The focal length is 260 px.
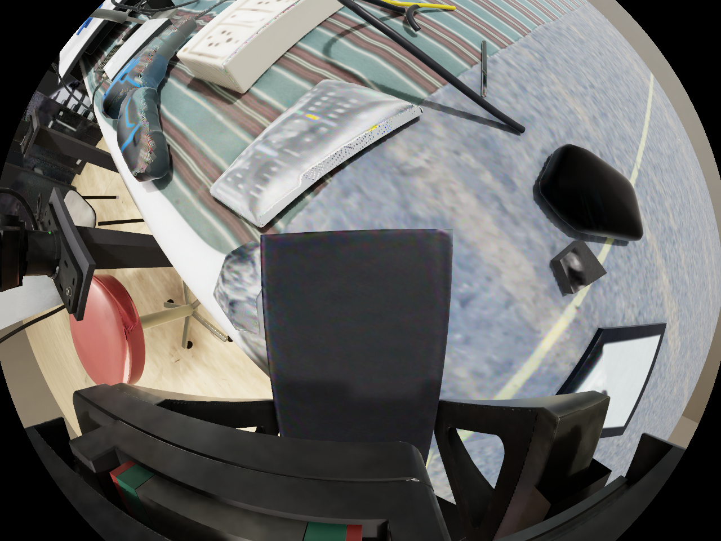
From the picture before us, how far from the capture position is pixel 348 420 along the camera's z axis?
91mm

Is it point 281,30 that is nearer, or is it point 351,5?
point 351,5

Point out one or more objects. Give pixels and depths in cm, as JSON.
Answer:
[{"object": "red stool", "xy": [110, 349], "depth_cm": 38.6}, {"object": "white power strip", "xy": [257, 46], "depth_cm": 15.2}, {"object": "blue black cordless drill", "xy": [139, 85], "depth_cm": 15.2}, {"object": "rounded black block", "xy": [590, 203], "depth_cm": 15.8}, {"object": "dark tapered slab", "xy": [387, 292], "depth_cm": 9.1}, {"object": "silver wedge-shaped package", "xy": [357, 111], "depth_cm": 17.2}]

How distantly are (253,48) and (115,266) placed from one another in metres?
0.423

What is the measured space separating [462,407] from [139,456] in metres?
0.083

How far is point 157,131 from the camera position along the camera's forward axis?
16.3 cm

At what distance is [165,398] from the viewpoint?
0.038 metres

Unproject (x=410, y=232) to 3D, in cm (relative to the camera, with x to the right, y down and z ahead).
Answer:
(1.8, -1.4, 9.0)

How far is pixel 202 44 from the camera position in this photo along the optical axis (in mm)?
139

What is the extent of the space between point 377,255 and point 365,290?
13 millimetres

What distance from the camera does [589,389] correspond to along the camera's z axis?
7.43 inches

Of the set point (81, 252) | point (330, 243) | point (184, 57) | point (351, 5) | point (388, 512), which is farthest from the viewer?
point (81, 252)

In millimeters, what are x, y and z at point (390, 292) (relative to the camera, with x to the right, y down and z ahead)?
(11, 8, 91)

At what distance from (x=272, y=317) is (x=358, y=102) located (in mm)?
173

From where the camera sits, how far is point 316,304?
0.297ft

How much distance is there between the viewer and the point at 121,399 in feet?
0.094

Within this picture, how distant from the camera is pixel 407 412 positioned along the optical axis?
91 millimetres

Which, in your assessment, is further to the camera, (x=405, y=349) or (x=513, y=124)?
(x=513, y=124)
